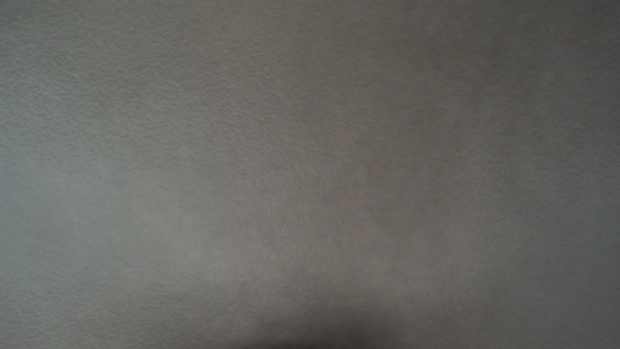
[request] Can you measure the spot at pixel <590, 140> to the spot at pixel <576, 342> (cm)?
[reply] 5.5 cm
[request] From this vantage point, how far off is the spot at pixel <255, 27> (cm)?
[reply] 16.1 cm
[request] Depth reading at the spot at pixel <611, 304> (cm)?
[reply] 16.4 cm
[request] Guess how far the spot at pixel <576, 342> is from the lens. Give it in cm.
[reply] 16.5 cm
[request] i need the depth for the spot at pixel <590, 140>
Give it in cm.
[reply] 16.1 cm
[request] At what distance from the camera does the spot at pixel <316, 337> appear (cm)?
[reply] 16.7 cm
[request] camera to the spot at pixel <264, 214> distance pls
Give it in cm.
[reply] 16.4 cm
